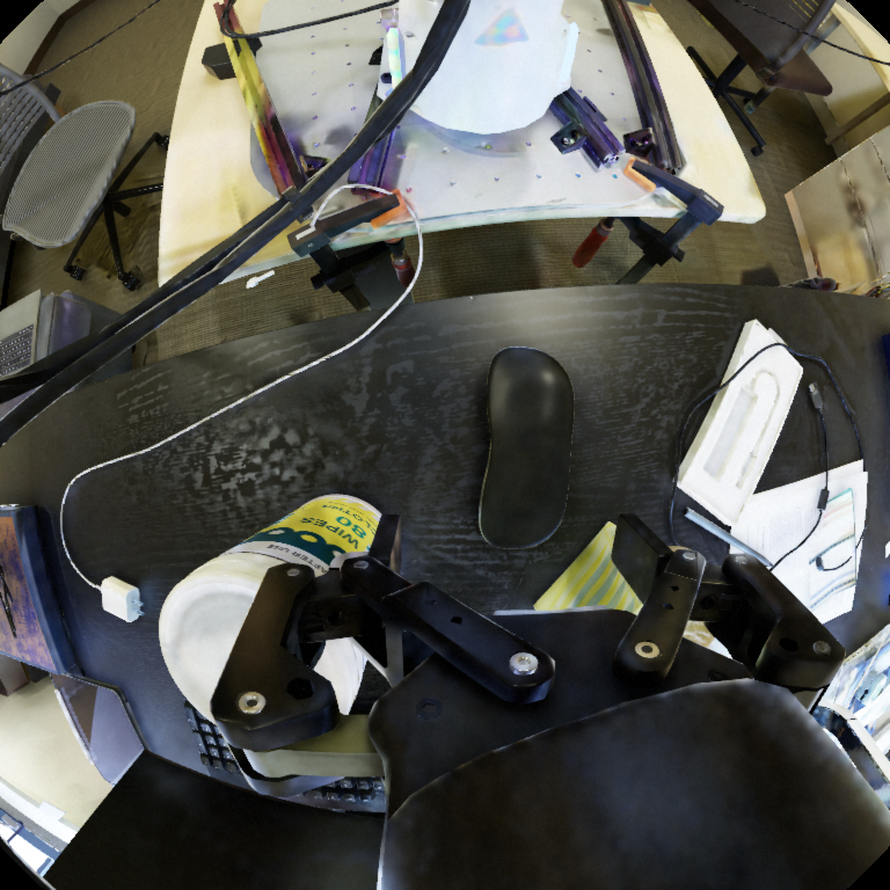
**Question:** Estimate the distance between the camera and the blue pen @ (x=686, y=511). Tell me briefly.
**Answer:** It's about 361 mm away.

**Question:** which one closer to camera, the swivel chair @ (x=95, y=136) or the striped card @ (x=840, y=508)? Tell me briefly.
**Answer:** The striped card is nearer.

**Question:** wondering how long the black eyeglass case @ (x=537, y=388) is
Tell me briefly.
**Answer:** Around 164 mm, longest side.

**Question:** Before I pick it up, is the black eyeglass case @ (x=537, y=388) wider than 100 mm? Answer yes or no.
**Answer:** No

